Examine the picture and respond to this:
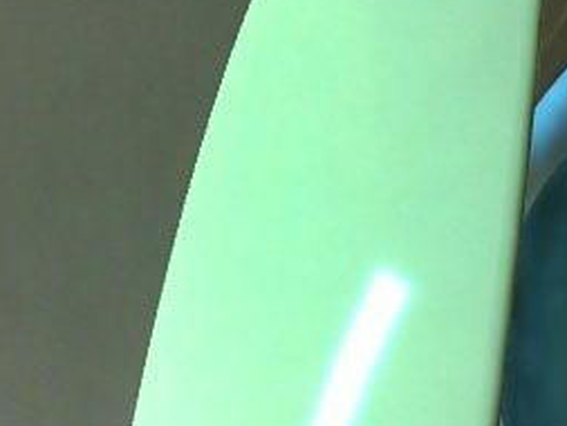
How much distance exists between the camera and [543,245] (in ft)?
0.65

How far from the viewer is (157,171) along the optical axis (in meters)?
0.37

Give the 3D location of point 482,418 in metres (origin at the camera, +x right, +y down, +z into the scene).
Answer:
(0.009, 0.009, 0.034)

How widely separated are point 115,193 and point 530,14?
0.32 meters

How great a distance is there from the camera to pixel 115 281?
1.051 ft

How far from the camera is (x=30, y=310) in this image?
0.987 feet

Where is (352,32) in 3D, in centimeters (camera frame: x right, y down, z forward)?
(0.4, -1.1, 4.7)

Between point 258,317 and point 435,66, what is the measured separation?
17 mm

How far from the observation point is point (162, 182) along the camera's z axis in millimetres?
362

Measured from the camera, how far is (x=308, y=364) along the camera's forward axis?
3.8cm

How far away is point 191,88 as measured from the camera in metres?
0.41

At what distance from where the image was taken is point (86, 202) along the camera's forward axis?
0.34 m

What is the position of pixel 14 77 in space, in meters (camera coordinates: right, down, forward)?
(-0.147, -0.074, 0.381)

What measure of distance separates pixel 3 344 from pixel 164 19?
234mm

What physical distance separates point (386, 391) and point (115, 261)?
0.993 feet

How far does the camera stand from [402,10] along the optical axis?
0.151 ft
